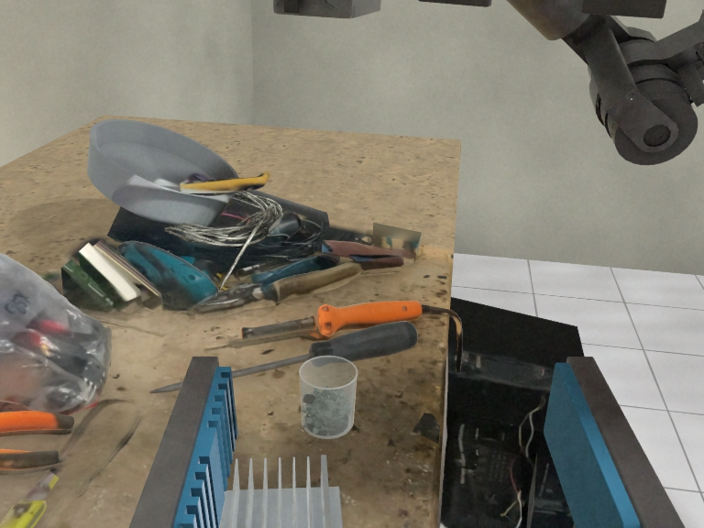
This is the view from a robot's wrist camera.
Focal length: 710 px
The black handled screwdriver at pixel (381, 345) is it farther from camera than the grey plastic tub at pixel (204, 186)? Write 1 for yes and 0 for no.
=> 0
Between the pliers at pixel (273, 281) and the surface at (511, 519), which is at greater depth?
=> the surface at (511, 519)
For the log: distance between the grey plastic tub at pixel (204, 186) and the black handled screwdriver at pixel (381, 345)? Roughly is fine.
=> ~28 centimetres
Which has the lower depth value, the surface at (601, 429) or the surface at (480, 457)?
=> the surface at (601, 429)
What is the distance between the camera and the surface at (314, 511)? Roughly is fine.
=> ~47 centimetres
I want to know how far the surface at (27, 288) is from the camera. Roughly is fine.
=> ~66 centimetres
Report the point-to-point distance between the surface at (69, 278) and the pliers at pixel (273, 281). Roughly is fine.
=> ~21 centimetres
